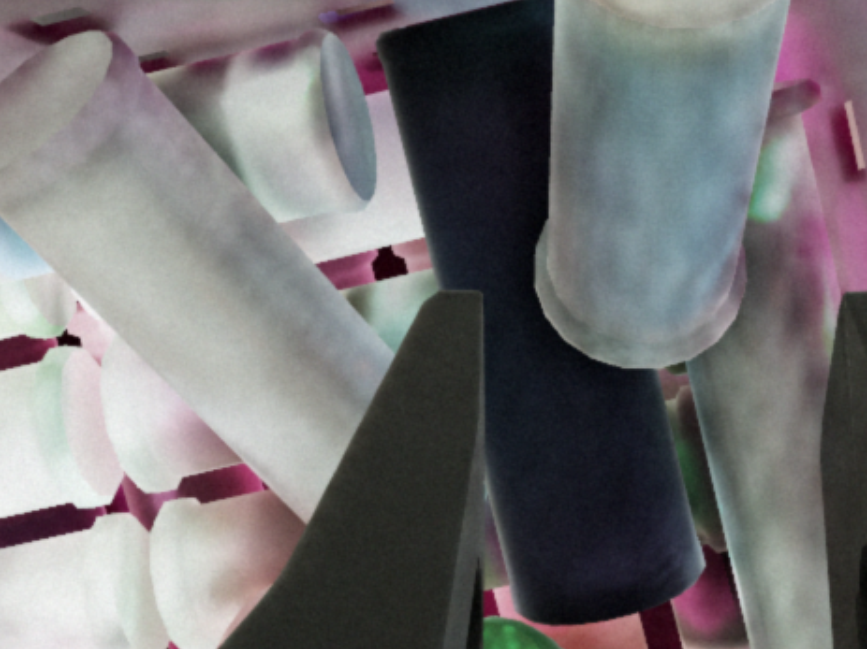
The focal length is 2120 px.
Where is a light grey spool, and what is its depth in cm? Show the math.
Position in the image: (266, 376)
Edge pixels: (119, 337), (256, 199)
Apparent size = sqrt((256 - 119)^2 + (337 - 199)^2) = 194 px
Actual size: about 1.5 cm
Distance from the camera = focal length * actual size / apparent size = 2120 * 1.5 / 194 = 16.4 cm
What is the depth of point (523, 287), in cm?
17.0
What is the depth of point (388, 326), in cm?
19.1
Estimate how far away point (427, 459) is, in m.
0.103
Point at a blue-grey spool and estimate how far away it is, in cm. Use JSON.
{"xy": [654, 206], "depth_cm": 14.3}
